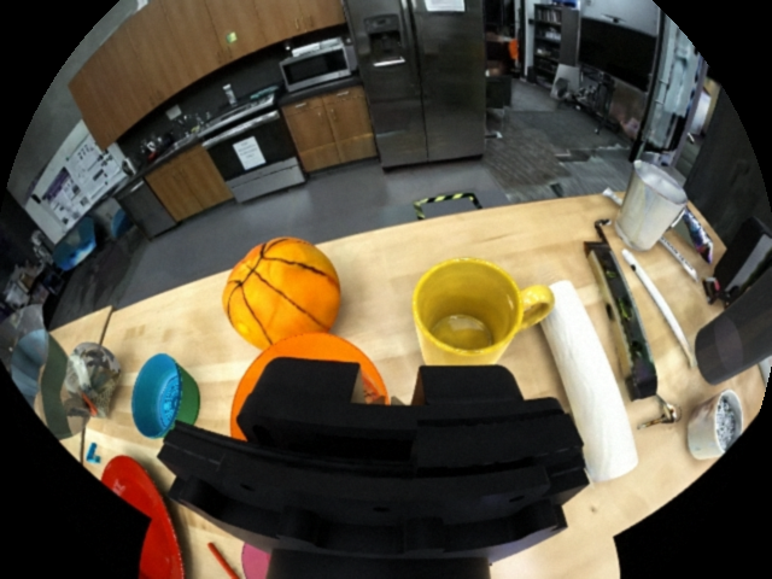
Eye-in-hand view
The planar move that aligns the end effector with the whitish grey cup at <649, 200> is 353 mm right and 135 mm up.
The sideways correction needed to align the end effector with the small black spirit level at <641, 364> is 284 mm right.
Lining the jaws up with the orange pumpkin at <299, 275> requires a translation of 87 mm left and 30 mm up.
